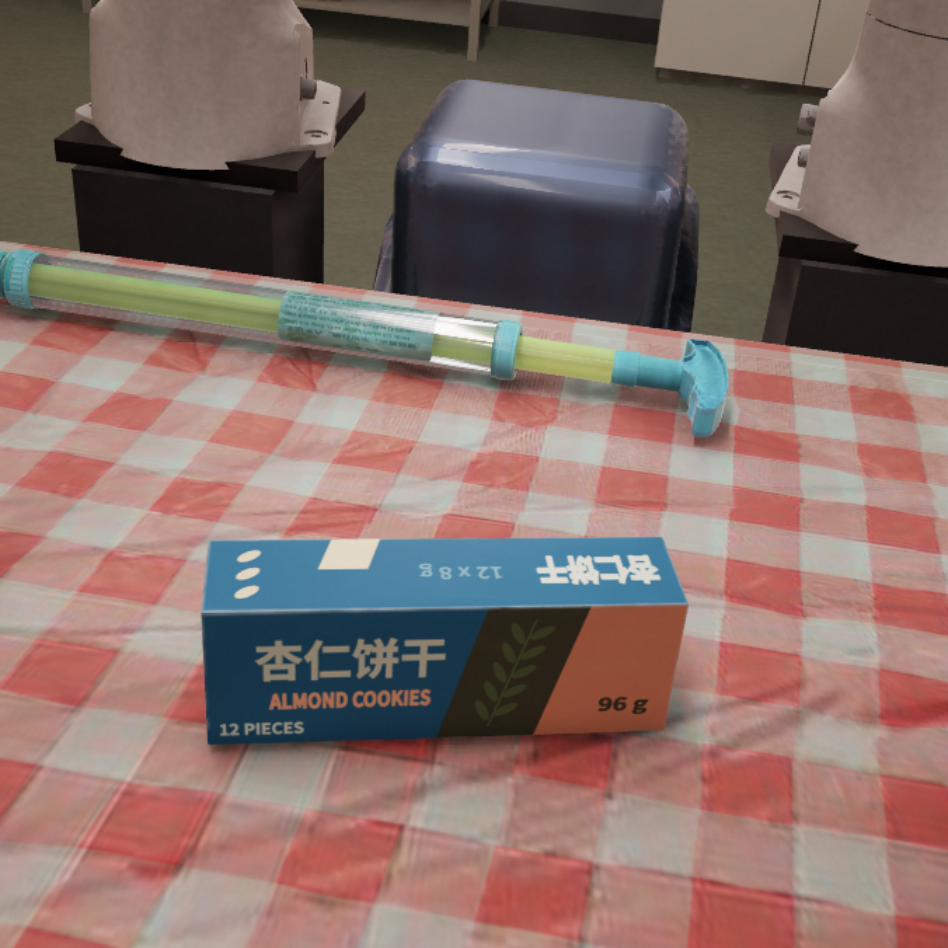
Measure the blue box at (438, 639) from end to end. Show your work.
True span ≈ 16.0 cm
Edge pixels: (202, 642), (682, 637)
Apparent span = √((682 − 202)² + (642 − 637)²) = 480 px
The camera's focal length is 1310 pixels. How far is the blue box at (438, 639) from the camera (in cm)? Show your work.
Distance = focal length × true span ÷ apparent span = 1310 × 16.0 ÷ 480 = 43.7 cm
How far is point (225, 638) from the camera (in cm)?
41.9
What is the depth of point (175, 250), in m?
0.92
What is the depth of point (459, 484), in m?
0.60
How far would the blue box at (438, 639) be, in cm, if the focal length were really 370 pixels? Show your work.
Distance = focal length × true span ÷ apparent span = 370 × 16.0 ÷ 480 = 12.3 cm
